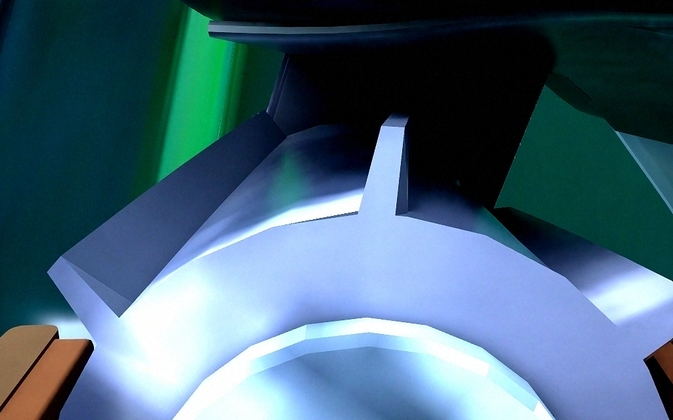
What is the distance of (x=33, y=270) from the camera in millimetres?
612

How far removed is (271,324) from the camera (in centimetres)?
4.4

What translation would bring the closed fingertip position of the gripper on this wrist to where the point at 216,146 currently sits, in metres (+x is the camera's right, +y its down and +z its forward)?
(-0.014, -0.023, 0.013)

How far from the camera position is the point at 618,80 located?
9.4 centimetres

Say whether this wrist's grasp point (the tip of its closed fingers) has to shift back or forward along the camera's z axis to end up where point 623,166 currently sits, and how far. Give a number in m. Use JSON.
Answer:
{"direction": "forward", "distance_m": 0.246}

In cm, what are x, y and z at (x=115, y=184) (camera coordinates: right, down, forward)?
(-17.2, -2.0, 57.5)

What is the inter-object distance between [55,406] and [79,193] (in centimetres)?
58.2

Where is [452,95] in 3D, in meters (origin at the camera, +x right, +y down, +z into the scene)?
(0.019, -0.018, 0.119)

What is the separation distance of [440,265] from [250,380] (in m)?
0.013

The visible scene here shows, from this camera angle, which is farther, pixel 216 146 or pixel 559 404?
pixel 216 146

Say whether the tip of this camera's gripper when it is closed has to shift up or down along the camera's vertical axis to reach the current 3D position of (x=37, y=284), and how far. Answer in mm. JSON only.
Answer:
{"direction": "down", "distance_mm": 44}

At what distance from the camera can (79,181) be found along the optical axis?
61.1cm

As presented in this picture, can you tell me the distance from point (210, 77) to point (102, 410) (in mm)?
483

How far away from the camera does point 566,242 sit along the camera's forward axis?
7.0 cm

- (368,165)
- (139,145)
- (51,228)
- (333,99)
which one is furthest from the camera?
(51,228)

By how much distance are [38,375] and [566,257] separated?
4.5cm

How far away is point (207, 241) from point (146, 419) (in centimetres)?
1.3

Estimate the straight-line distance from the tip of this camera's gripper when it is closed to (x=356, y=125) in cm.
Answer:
4.9

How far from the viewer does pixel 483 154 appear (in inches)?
4.78

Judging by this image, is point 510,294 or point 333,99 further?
point 333,99

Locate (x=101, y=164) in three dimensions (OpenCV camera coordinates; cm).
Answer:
(-18.9, -3.7, 59.8)

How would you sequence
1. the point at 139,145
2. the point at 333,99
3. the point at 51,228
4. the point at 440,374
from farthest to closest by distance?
1. the point at 51,228
2. the point at 139,145
3. the point at 333,99
4. the point at 440,374

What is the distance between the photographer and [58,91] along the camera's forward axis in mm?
687

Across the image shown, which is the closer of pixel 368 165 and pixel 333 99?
pixel 368 165

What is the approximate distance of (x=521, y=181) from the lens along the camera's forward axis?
0.339 meters

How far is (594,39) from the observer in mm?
70

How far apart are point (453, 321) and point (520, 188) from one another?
0.305 metres
